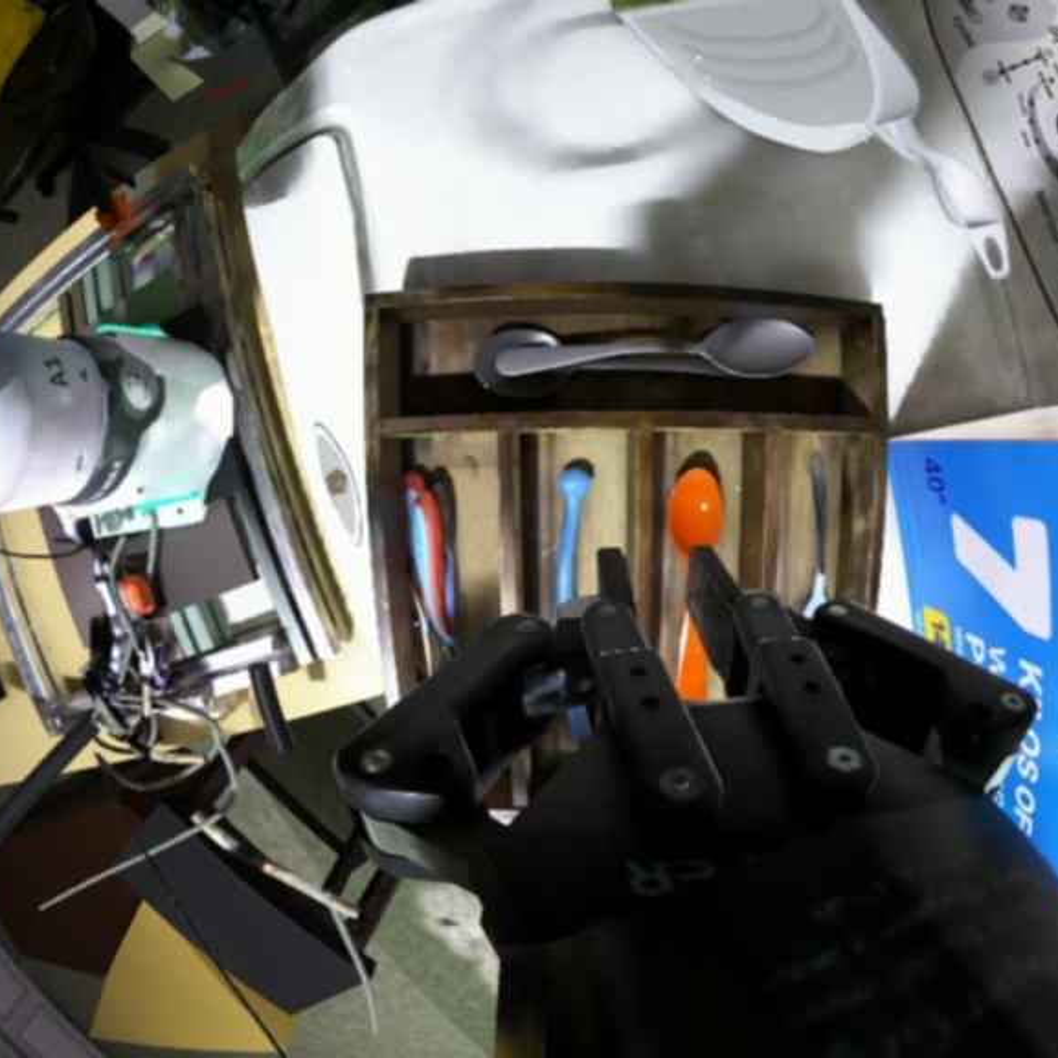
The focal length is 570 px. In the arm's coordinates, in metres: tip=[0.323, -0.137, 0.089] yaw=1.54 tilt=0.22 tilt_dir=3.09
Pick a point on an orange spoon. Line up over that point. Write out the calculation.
Orange spoon: pixel (697, 522)
Spot straight below the gripper: (607, 513)
Gap right in the picture ≈ 0.052 m
Gap up in the picture ≈ -0.006 m
Picture right, in the arm's axes = (cos(yaw), sin(yaw)) = (cos(1.54), sin(1.54)) = (0.031, 1.000)
Picture up, in the arm's axes = (-sin(yaw), cos(yaw)) = (-1.000, 0.031)
Move = gap right × picture right + gap up × picture up = 0.052 × (0.031, 1.000) + (-0.006) × (-1.000, 0.031) = (0.008, 0.052) m
Target = tip + move = (0.323, -0.137) + (0.008, 0.052) = (0.331, -0.085) m
Distance to move = √(0.008² + 0.052²) = 0.053 m
Lined up to begin with (within 0.02 m)? 0.053 ≥ 0.02, so no
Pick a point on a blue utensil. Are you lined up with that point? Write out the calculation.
Blue utensil: pixel (579, 485)
Spot straight below the gripper: (607, 513)
Gap right in the picture ≈ -0.017 m
Gap up in the picture ≈ 0.017 m
Picture right, in the arm's axes = (cos(yaw), sin(yaw)) = (cos(1.54), sin(1.54)) = (0.031, 1.000)
Picture up, in the arm's axes = (-sin(yaw), cos(yaw)) = (-1.000, 0.031)
Move = gap right × picture right + gap up × picture up = -0.017 × (0.031, 1.000) + 0.017 × (-1.000, 0.031) = (-0.018, -0.016) m
Target = tip + move = (0.323, -0.137) + (-0.018, -0.016) = (0.305, -0.153) m
Distance to move = √((-0.018)² + (-0.016)²) = 0.024 m
Lined up (within 0.02 m)? 0.024 ≥ 0.02, so no
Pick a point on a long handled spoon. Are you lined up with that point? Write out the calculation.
Long handled spoon: pixel (759, 344)
Spot straight below the gripper: (607, 513)
Gap right in the picture ≈ 0.094 m
Gap up in the picture ≈ 0.100 m
Picture right, in the arm's axes = (cos(yaw), sin(yaw)) = (cos(1.54), sin(1.54)) = (0.031, 1.000)
Picture up, in the arm's axes = (-sin(yaw), cos(yaw)) = (-1.000, 0.031)
Move = gap right × picture right + gap up × picture up = 0.094 × (0.031, 1.000) + 0.100 × (-1.000, 0.031) = (-0.097, 0.097) m
Target = tip + move = (0.323, -0.137) + (-0.097, 0.097) = (0.226, -0.040) m
Distance to move = √((-0.097)² + 0.097²) = 0.137 m
Lined up (within 0.02 m)? 0.137 ≥ 0.02, so no
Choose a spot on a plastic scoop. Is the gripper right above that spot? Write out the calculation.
Plastic scoop: pixel (840, 94)
Spot straight below the gripper: (607, 513)
Gap right in the picture ≈ 0.183 m
Gap up in the picture ≈ 0.306 m
Picture right, in the arm's axes = (cos(yaw), sin(yaw)) = (cos(1.54), sin(1.54)) = (0.031, 1.000)
Picture up, in the arm's axes = (-sin(yaw), cos(yaw)) = (-1.000, 0.031)
Move = gap right × picture right + gap up × picture up = 0.183 × (0.031, 1.000) + 0.306 × (-1.000, 0.031) = (-0.300, 0.192) m
Target = tip + move = (0.323, -0.137) + (-0.300, 0.192) = (0.023, 0.055) m
Distance to move = √((-0.300)² + 0.192²) = 0.356 m
Lined up (within 0.02 m)? 0.356 ≥ 0.02, so no
